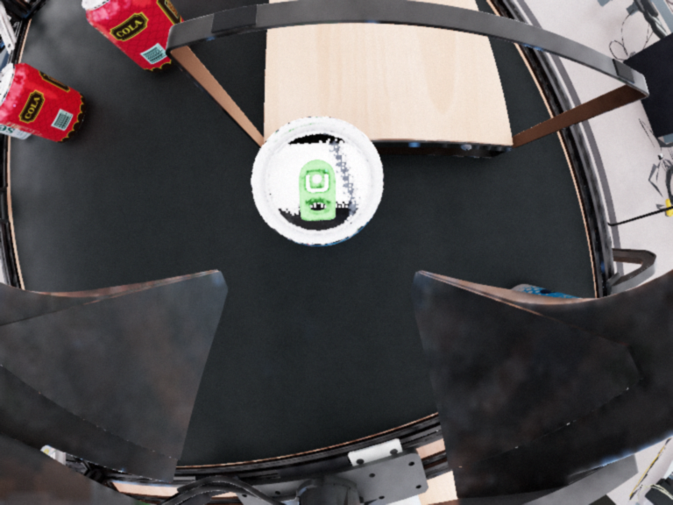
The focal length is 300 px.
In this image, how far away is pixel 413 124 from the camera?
0.659 feet

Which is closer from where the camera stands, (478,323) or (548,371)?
(548,371)

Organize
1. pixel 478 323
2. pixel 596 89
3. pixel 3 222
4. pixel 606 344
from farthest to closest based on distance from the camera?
pixel 596 89
pixel 3 222
pixel 478 323
pixel 606 344

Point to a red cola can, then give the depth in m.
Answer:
(58,104), 0.187 m

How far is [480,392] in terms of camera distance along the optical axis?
56mm

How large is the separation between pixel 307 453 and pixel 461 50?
41.0 centimetres

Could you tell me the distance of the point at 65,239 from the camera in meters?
0.25

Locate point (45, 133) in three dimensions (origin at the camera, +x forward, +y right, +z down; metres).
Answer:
(0.194, -0.319, -0.130)

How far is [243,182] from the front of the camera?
0.804ft

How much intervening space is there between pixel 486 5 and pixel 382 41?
0.624 ft

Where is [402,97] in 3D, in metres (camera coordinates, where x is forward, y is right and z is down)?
(0.200, 0.050, -0.116)

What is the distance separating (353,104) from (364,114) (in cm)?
1.1

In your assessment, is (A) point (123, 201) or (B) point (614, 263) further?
(B) point (614, 263)

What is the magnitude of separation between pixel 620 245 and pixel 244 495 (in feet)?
6.16

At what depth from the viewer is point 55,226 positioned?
24.5 centimetres

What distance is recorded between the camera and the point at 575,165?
9.50 inches

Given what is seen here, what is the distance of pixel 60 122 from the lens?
20.1cm

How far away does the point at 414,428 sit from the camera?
10.06 inches

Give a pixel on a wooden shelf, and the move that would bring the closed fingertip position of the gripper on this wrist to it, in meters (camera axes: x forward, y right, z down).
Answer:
(452, 86), offset (0.087, 0.100, -0.143)
